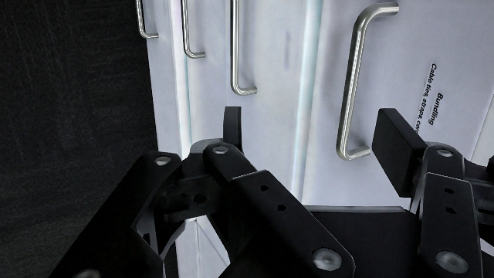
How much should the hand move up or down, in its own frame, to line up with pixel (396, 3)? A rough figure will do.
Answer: Up 4 centimeters.
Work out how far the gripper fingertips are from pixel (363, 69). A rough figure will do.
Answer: Approx. 11 centimeters.
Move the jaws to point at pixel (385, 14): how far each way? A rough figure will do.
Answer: Right 6 centimeters, then up 3 centimeters.
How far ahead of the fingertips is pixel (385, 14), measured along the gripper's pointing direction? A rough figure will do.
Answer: Approx. 8 centimeters.
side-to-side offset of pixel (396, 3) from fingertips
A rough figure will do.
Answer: Right 6 centimeters.
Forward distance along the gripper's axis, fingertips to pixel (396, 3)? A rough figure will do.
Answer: Approx. 8 centimeters.
